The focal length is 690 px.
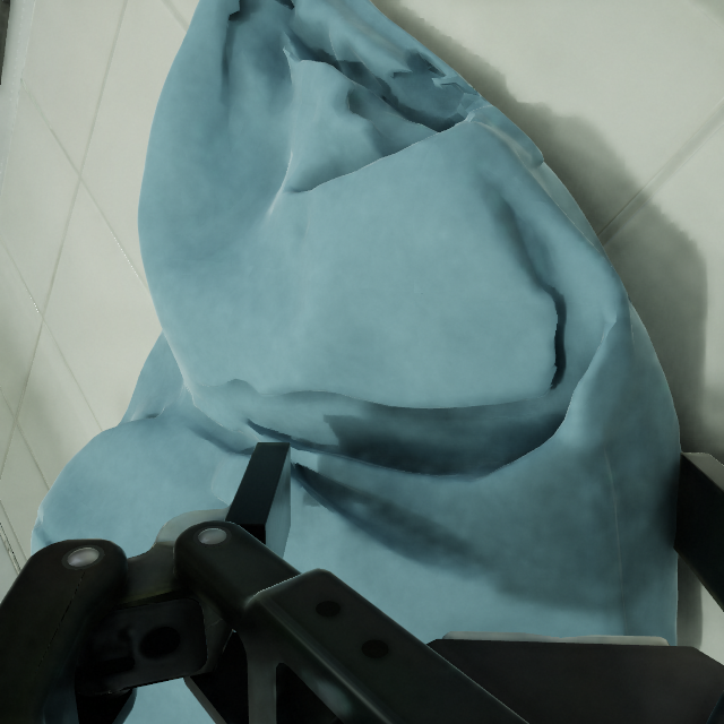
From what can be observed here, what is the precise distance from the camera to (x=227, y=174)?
18.2cm

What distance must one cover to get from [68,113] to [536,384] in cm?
30.9

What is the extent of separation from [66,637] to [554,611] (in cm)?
9.4

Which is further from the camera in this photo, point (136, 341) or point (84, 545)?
point (136, 341)

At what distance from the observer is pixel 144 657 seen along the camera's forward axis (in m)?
0.103

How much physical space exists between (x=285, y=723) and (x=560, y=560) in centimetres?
6.8

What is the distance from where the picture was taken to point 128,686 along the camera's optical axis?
10.3 cm

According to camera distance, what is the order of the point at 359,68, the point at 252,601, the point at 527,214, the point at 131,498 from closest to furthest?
the point at 252,601 < the point at 527,214 < the point at 359,68 < the point at 131,498

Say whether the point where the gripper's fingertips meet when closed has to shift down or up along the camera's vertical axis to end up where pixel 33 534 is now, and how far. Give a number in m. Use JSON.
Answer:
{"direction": "down", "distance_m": 0.031}

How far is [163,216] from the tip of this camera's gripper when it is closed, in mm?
103

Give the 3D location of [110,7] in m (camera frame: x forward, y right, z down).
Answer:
(0.301, -0.110, -0.155)

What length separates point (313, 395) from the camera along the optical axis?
0.164m

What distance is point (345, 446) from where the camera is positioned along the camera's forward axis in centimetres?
17.2

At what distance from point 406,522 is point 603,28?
0.398ft

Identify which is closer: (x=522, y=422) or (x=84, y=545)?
(x=84, y=545)

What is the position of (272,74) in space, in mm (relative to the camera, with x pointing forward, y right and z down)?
(182, -24, -76)

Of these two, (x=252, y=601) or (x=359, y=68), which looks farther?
(x=359, y=68)

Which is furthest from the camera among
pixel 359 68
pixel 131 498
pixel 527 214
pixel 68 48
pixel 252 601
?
pixel 68 48

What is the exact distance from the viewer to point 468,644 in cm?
9.0

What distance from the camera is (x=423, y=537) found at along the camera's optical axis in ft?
0.504

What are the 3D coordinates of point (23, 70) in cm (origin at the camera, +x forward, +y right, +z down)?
(37.6, -18.6, -16.0)

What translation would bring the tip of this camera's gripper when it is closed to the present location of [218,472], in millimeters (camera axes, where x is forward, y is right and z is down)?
(20, -66, 6)

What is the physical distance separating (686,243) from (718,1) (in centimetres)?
4.9

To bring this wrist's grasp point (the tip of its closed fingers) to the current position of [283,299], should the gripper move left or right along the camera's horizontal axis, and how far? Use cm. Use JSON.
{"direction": "left", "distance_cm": 4.5}

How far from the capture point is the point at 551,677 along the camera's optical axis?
8.4 cm

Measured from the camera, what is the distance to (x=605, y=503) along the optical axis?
130 millimetres

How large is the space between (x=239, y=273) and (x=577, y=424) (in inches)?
3.54
